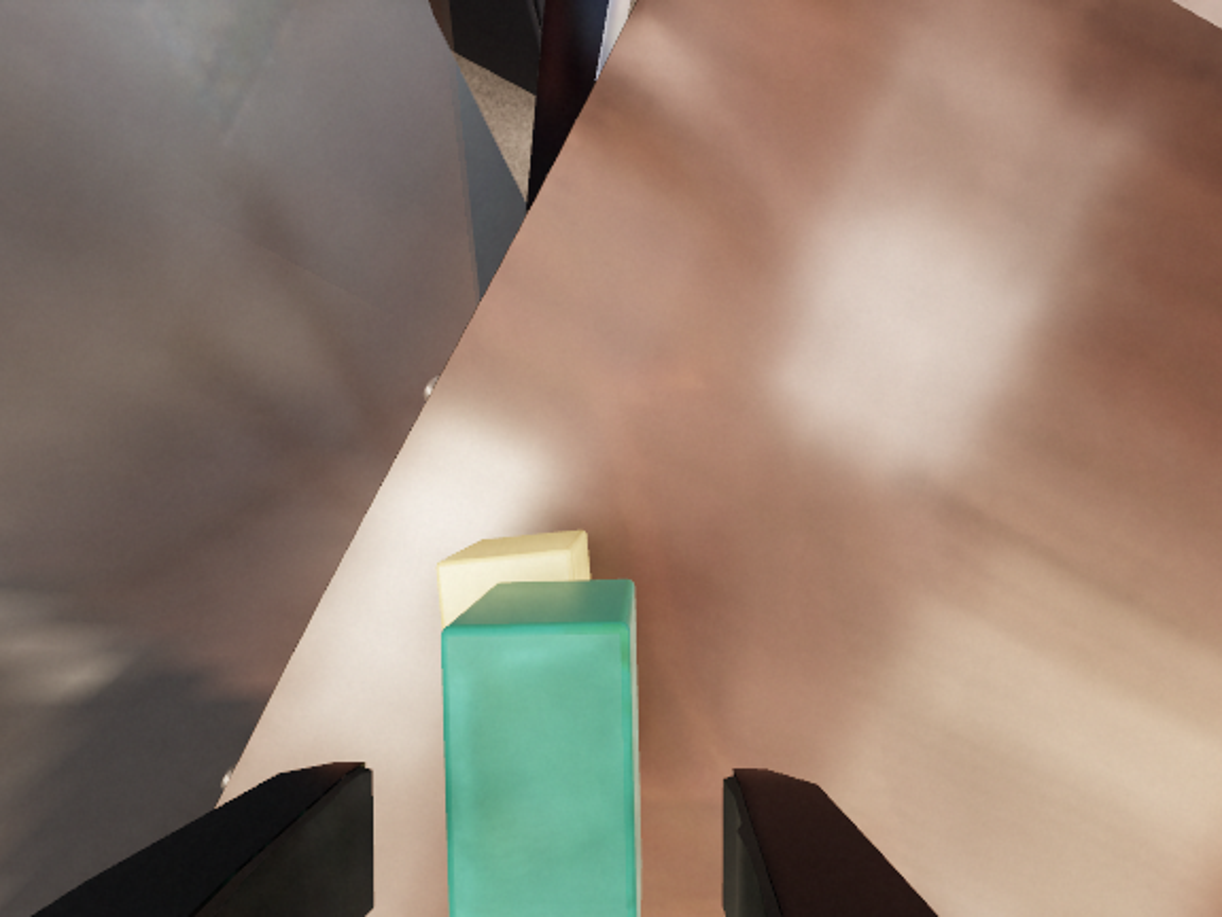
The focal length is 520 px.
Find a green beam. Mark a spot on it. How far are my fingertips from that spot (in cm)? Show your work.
Where the fingertips would meet: at (552, 815), depth ≈ 7.8 cm
Green beam: at (512, 750), depth ≈ 7.9 cm
Ahead = object depth - fingertip depth = 7.9 - 7.8 = 0.1 cm
Right of the fingertips ≈ -0.6 cm
Down from the fingertips ≈ -1.0 cm
Straight-line distance = √(ahead² + right² + down²) = √(0.1² + (-0.6)² + (-1.0)²) = 1.2 cm
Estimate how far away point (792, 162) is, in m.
0.14
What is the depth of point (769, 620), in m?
0.14
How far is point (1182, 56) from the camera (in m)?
0.14
